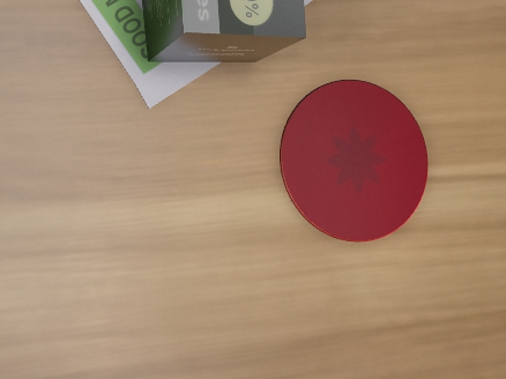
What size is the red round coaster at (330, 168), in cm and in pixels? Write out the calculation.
True size ~ 9.0 cm
Edges: (354, 80), (354, 241)
Apparent size = 241 - 80 = 161 px
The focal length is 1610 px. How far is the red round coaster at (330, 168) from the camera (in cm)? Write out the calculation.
Distance from the camera = focal length * true size / apparent size = 1610 * 9.0 / 161 = 90.0 cm
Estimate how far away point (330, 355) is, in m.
0.874
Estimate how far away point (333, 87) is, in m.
0.887
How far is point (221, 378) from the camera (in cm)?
84.4
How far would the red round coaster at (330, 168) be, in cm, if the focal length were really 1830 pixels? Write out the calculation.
Distance from the camera = focal length * true size / apparent size = 1830 * 9.0 / 161 = 102.3 cm
